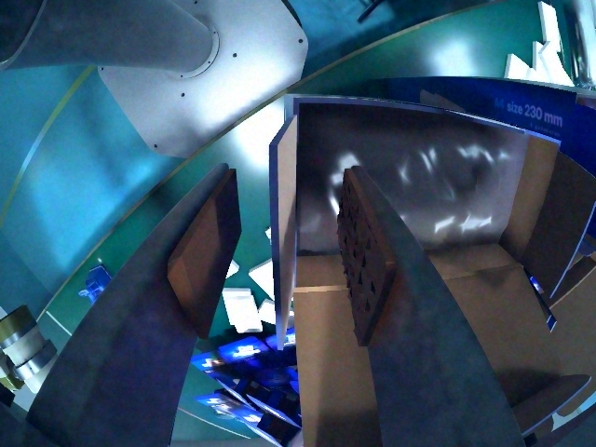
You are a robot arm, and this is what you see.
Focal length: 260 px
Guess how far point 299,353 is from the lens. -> 3.2 inches.
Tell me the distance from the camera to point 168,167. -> 42.9 inches.
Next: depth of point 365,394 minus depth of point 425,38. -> -10.2 inches.
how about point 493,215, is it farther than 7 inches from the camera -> No.
